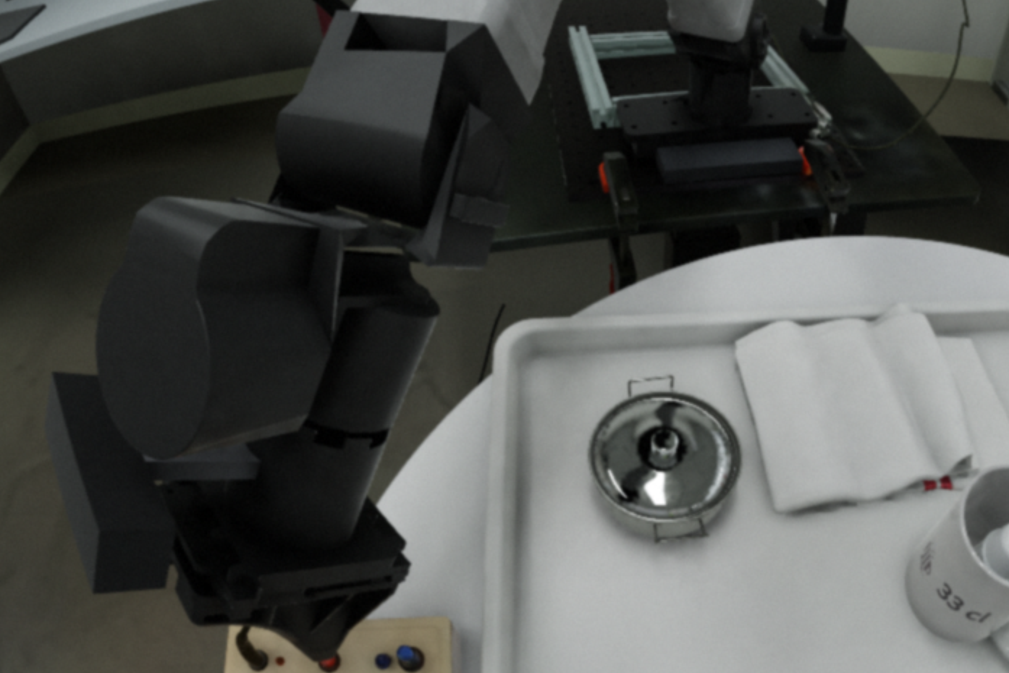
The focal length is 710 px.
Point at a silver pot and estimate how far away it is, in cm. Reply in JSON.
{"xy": [672, 526], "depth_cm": 43.3}
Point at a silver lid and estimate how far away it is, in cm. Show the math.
Location: (647, 437)
Edges: (592, 458), (736, 458)
Apparent size = 736 - 592 = 144 px
Real size ≈ 9.3 cm
Depth = focal length * real size / apparent size = 710 * 9.3 / 144 = 45.9 cm
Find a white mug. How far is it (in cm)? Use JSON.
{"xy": [953, 579], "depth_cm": 35.5}
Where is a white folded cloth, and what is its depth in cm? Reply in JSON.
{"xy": [889, 385], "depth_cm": 49.0}
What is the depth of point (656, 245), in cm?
171.2
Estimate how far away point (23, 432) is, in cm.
141.3
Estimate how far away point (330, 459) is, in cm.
24.1
